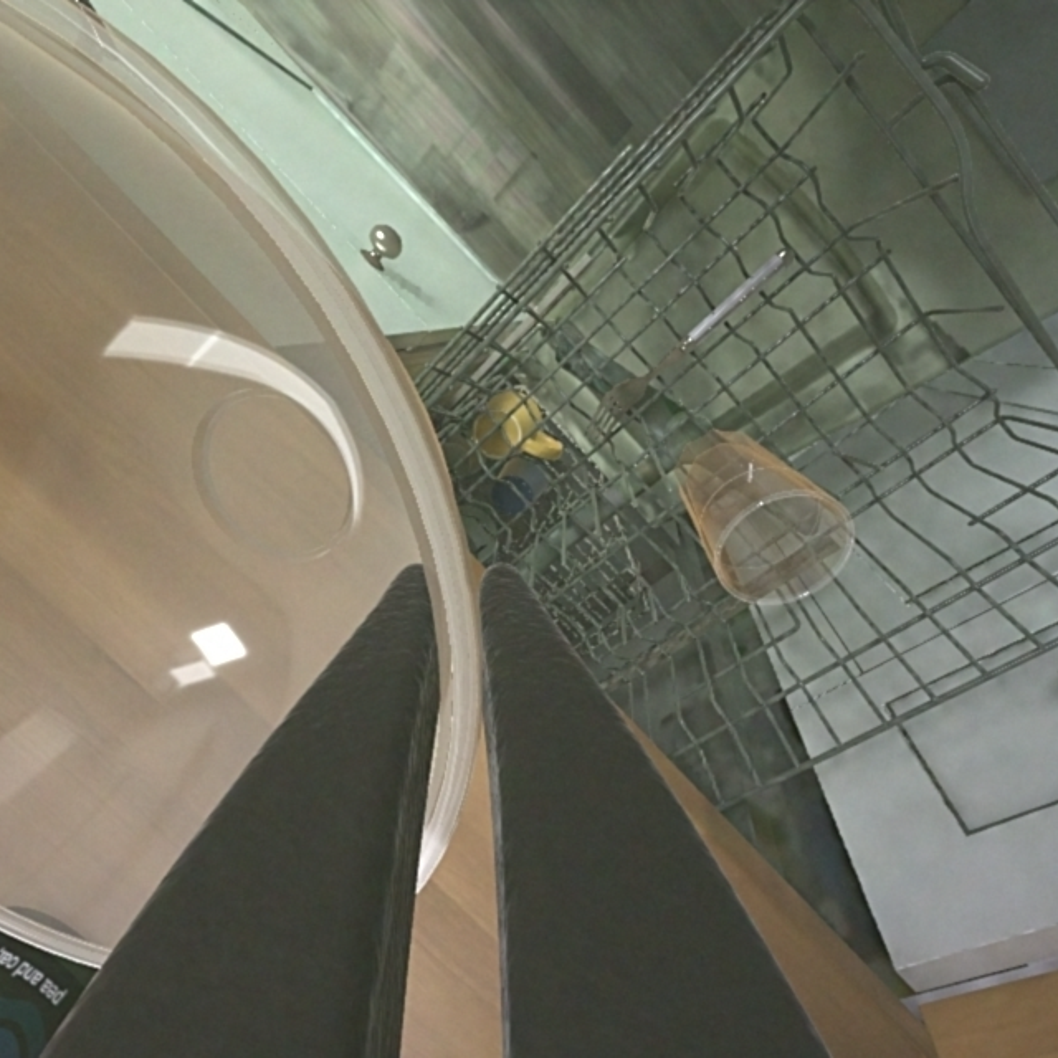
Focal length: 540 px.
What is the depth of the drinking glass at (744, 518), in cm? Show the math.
Actual size ≈ 14.4 cm
Endpoints: (674, 467), (831, 581)
Apparent size = √((831 - 674)² + (581 - 467)²) = 194 px
Distance from the camera = focal length × actual size / apparent size = 540 × 14.4 / 194 = 40.1 cm
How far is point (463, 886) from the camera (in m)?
0.30
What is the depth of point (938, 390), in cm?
75.0
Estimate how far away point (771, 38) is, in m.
0.25
